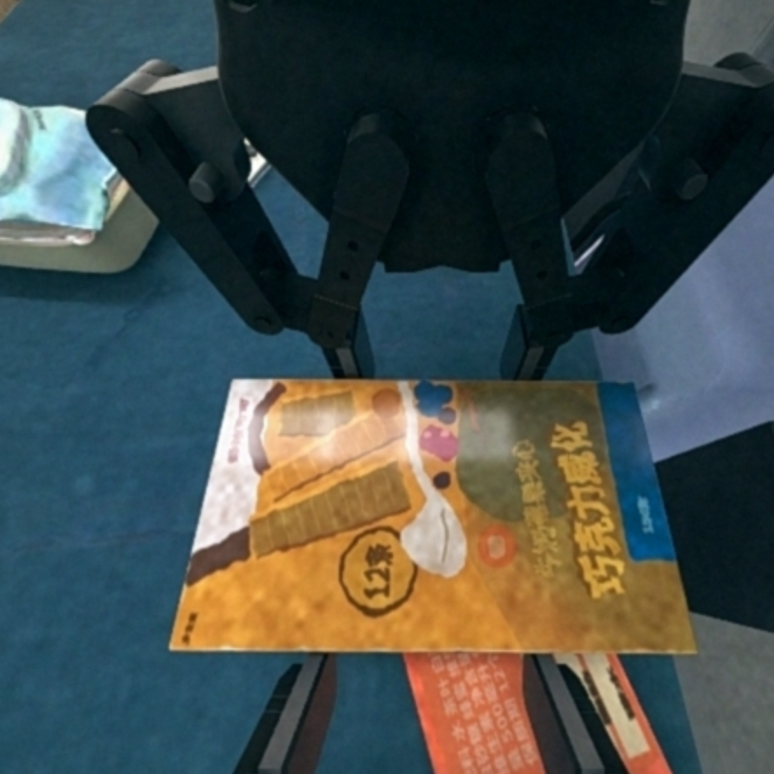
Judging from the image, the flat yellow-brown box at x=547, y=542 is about 15.1 cm long.
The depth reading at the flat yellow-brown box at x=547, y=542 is 10.6 cm.
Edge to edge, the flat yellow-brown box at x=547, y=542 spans 8.5 cm.
